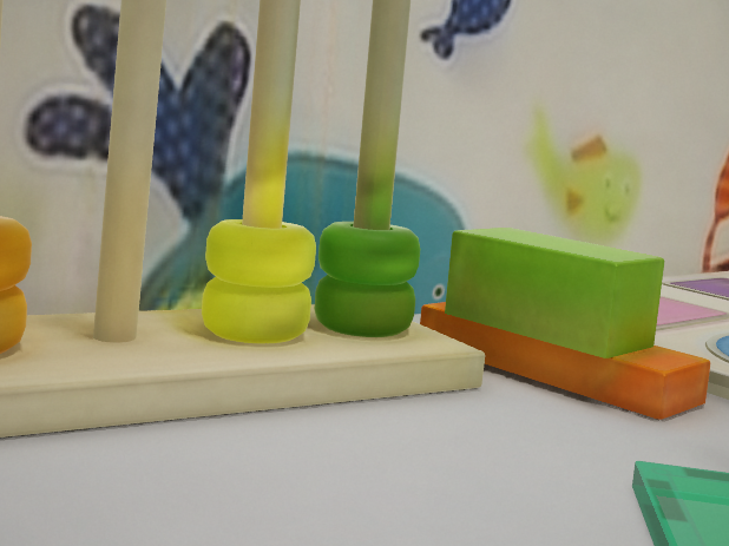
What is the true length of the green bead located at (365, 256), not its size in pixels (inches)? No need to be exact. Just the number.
1
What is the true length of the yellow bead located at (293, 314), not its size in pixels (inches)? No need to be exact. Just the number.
1
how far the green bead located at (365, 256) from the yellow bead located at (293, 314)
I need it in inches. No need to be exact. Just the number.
1
